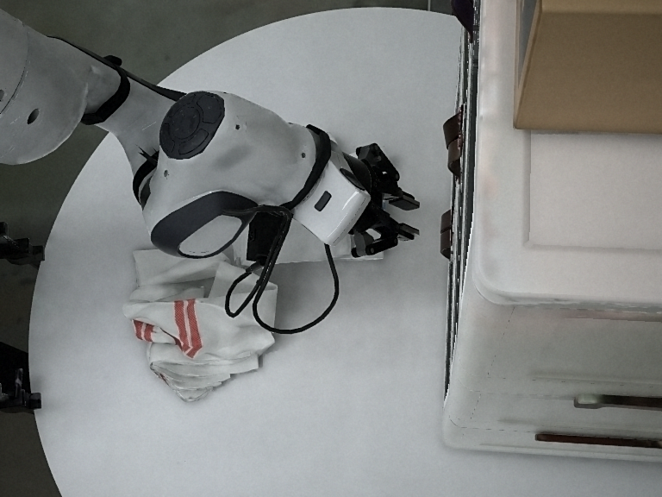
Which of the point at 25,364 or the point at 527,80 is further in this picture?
the point at 25,364

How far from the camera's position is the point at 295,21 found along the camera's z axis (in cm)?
134.3

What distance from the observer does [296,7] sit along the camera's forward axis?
2.19m

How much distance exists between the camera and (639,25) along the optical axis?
302 mm

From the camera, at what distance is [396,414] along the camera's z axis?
116.9 centimetres

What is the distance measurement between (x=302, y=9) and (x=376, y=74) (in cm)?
94.5

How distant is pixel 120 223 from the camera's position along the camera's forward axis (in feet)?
4.19

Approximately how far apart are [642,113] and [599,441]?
22.33 inches

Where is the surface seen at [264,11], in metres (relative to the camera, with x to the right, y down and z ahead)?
(-0.161, -0.569, 2.193)

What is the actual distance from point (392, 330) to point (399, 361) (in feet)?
0.14

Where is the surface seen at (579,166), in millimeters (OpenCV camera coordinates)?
(105, -35, 385)

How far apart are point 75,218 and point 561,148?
100.8cm

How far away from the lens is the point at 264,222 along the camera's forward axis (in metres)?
0.98

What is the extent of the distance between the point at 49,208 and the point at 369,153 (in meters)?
1.28

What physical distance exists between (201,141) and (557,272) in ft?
1.63

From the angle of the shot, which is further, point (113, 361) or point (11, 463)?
point (11, 463)

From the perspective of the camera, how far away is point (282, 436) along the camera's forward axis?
1174mm

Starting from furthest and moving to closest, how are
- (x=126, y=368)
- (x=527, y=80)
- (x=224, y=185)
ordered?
(x=126, y=368) > (x=224, y=185) > (x=527, y=80)

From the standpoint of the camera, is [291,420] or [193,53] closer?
[291,420]

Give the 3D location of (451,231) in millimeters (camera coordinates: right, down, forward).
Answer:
(135, -19, 1026)

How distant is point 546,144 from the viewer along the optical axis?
1.277 feet

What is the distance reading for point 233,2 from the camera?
2.21 metres

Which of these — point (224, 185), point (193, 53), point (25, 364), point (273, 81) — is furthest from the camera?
point (193, 53)
